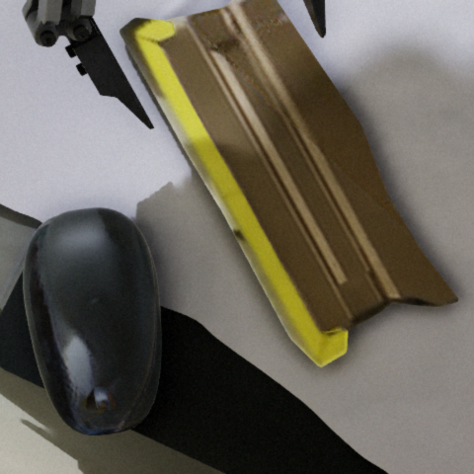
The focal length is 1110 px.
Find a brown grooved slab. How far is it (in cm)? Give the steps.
Position in the image: (248, 92)
Endpoints: (202, 11), (373, 316)
Size in pixels = √((373 − 202)² + (316 − 11)²) = 350 px
Physical size ≈ 16.5 cm
Distance from the camera = focal length × physical size ÷ size in pixels = 1110 × 16.5 ÷ 350 = 52.3 cm
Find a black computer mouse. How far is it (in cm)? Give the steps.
Position in the image: (105, 378)
Endpoints: (79, 209), (111, 434)
Size in pixels = √((111 − 79)² + (434 − 209)²) = 227 px
Physical size ≈ 10.2 cm
Distance from the camera = focal length × physical size ÷ size in pixels = 1110 × 10.2 ÷ 227 = 49.9 cm
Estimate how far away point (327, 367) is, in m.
0.515
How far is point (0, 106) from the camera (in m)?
0.515
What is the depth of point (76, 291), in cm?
48.2
